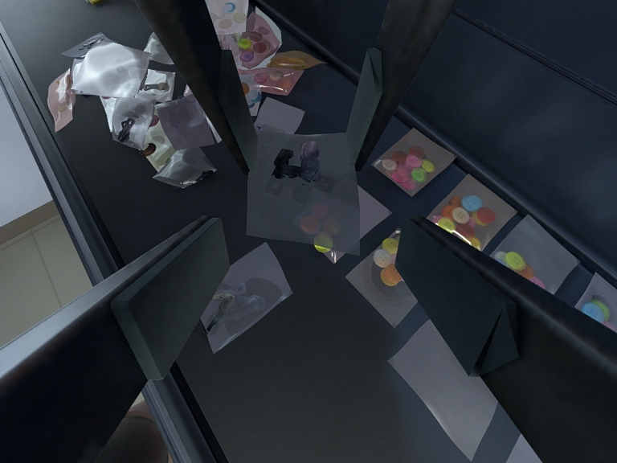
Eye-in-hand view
From the lens, the spot at pixel (21, 65) is about 9.7 inches away.
The Euclidean distance from the spot at pixel (21, 65) to the spot at pixel (195, 388) measures 16.4 inches.
The hardware packet near (282, 192) is at a depth of 3.8 inches.
The distance from the spot at pixel (559, 95) to the hardware packet near (282, 192) is 7.8 inches.
Between the spot at pixel (565, 144) and the spot at pixel (108, 215), the one closer to the camera is the spot at pixel (565, 144).
